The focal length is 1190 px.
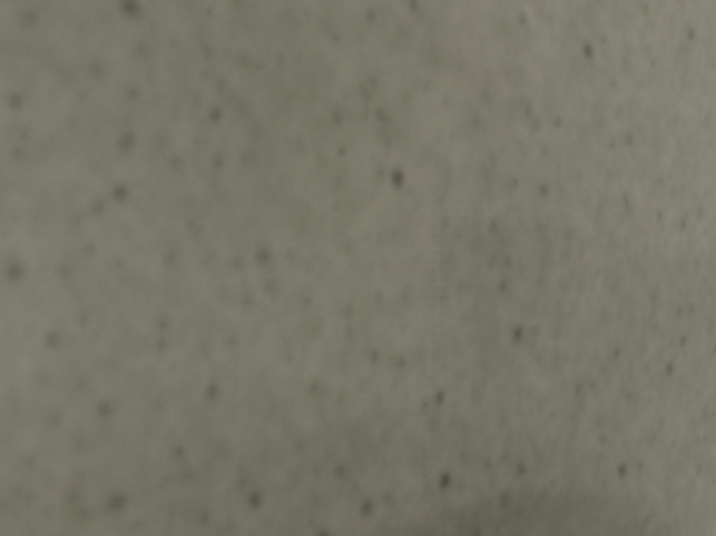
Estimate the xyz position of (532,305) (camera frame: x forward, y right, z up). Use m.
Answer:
(0.255, 0.037, -0.008)

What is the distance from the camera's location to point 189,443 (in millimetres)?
201

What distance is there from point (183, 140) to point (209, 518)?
65 mm

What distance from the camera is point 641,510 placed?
28.8 centimetres

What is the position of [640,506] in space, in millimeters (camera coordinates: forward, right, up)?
(287, 66, -56)

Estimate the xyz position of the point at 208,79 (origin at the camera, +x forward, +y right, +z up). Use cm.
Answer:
(19.7, -2.5, 3.1)

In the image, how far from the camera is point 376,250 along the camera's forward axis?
0.225 m

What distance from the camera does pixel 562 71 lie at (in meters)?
0.255

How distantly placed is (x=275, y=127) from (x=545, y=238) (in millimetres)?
75

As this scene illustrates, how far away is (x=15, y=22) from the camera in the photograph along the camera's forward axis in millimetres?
173

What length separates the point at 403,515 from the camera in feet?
0.776

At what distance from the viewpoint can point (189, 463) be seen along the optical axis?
0.202 metres

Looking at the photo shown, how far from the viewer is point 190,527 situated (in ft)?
0.667

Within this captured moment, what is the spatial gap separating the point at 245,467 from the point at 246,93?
0.065 m

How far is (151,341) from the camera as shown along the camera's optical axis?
0.194 meters
